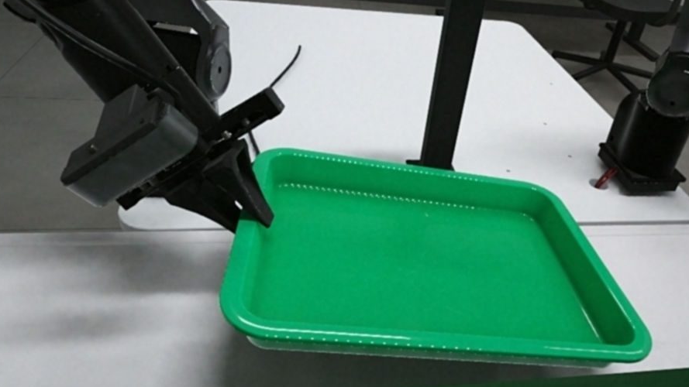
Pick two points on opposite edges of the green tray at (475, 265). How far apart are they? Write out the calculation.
True span ≈ 31.3 cm
Opposite edges: (231, 245), (606, 267)
Span in pixels = √((606 - 231)² + (267 - 245)²) = 376 px
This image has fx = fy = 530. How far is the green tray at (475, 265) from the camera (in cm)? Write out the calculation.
Distance = focal length × true span / span in pixels = 530 × 31.3 / 376 = 44.1 cm
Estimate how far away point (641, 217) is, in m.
0.648
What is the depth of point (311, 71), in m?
0.861
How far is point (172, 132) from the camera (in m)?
0.303
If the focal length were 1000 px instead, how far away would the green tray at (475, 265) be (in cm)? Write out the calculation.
Distance = focal length × true span / span in pixels = 1000 × 31.3 / 376 = 83.2 cm
